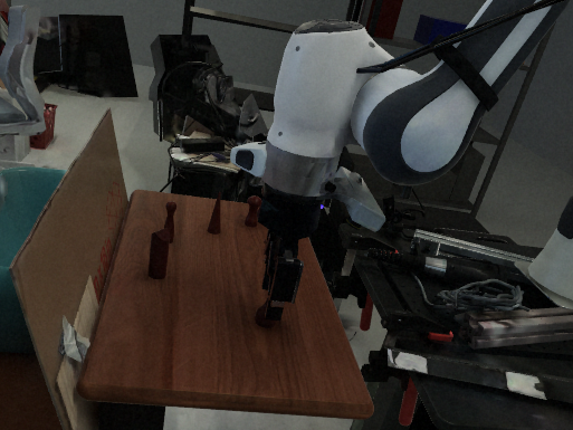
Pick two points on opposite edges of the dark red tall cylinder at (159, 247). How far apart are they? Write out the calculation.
Actual size ≈ 7.6 cm
Edge pixels: (156, 278), (161, 229)
Size in the image = √((161 - 156)² + (278 - 229)²) = 49 px
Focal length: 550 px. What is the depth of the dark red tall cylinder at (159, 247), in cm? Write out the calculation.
Distance = focal length × actual size / size in the image = 550 × 7.6 / 49 = 85.3 cm
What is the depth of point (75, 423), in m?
0.609
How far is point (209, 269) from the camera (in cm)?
86.7
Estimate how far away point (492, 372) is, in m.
0.744
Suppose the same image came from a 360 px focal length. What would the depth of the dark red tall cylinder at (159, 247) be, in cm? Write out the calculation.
Distance = focal length × actual size / size in the image = 360 × 7.6 / 49 = 55.8 cm
